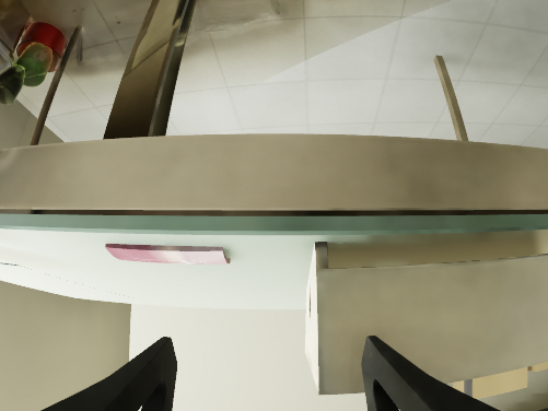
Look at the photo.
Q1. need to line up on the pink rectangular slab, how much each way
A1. 5.1 centimetres left and 0.2 centimetres up

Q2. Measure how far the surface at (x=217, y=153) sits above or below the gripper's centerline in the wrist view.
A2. 4.9 centimetres up

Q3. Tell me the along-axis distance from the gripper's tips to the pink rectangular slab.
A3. 6.7 centimetres

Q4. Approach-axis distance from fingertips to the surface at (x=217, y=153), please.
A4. 7.8 centimetres

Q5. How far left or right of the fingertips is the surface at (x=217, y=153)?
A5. 2.4 centimetres left

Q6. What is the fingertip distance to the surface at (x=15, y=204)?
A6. 15.5 centimetres

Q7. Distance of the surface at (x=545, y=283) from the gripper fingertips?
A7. 14.2 centimetres

